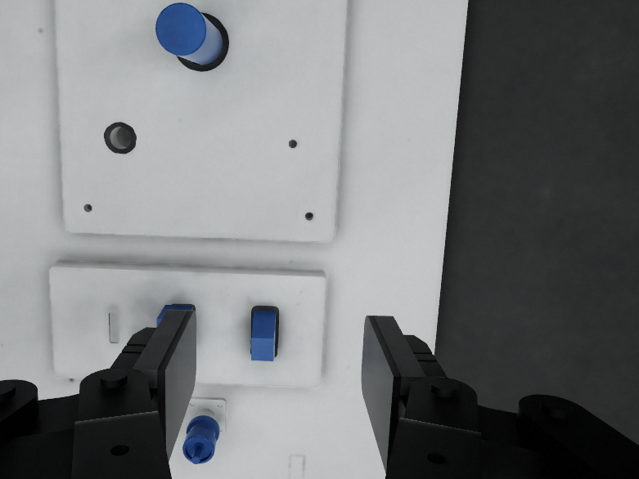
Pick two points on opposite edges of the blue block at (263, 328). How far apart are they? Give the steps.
Actual span ≈ 2.1 cm
Edge pixels: (262, 361), (264, 310)
Span in the image = √((264 − 262)² + (361 − 310)²) = 51 px
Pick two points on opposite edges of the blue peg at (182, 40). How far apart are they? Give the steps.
Actual span ≈ 1.6 cm
Edge pixels: (170, 53), (205, 18)
Span in the image = √((205 − 170)² + (53 − 18)²) = 49 px
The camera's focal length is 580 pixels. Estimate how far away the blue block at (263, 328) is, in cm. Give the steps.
Depth = focal length × actual span / span in the image = 580 × 2.1 / 51 = 23.9 cm
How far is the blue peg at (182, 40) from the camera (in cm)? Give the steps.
Depth = focal length × actual span / span in the image = 580 × 1.6 / 49 = 18.9 cm
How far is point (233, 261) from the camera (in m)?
0.251
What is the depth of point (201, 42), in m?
0.183
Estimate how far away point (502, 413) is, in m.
0.111
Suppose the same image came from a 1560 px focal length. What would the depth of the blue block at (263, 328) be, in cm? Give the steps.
Depth = focal length × actual span / span in the image = 1560 × 2.1 / 51 = 64.2 cm
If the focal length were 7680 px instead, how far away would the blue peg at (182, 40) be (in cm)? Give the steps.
Depth = focal length × actual span / span in the image = 7680 × 1.6 / 49 = 250.8 cm
